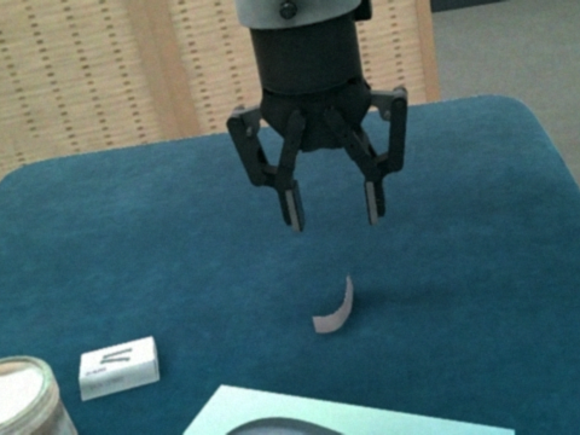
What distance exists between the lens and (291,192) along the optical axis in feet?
2.036

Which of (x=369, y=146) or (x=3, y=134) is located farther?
(x=3, y=134)

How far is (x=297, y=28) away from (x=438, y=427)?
0.280 meters

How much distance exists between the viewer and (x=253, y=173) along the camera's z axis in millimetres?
616

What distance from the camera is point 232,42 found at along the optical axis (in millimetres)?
1426

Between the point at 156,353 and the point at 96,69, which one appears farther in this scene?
the point at 96,69

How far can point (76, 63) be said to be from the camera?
140.2 centimetres

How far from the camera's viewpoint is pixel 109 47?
1.400 m

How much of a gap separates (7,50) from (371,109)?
65.2 cm

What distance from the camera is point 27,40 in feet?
4.504

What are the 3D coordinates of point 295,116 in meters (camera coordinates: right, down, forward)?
(0.004, -0.073, 0.582)

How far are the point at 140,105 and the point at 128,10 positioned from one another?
0.171 metres

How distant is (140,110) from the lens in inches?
57.32

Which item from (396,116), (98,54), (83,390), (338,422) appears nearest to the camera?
(338,422)

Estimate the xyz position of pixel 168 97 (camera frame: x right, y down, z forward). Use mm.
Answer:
(-217, -216, 1445)

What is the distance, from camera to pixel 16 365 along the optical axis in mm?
561

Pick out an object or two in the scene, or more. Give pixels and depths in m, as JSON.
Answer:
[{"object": "small white box", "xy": [132, 370], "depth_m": 0.621}, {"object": "curved thin strip", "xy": [329, 326], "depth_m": 0.630}]

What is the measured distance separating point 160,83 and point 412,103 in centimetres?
47.3
